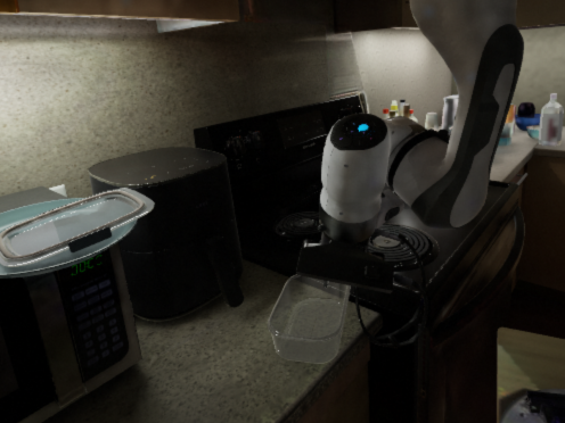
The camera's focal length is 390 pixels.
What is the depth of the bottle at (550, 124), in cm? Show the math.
True span ≈ 25.4 cm
Edge pixels: (549, 145), (554, 93)
Span in pixels = √((554 − 549)² + (145 − 93)²) = 52 px
Depth = focal length × true span ÷ span in pixels = 390 × 25.4 ÷ 52 = 190.5 cm
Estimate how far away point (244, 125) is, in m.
1.10
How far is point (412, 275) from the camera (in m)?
0.80
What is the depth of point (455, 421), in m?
0.93
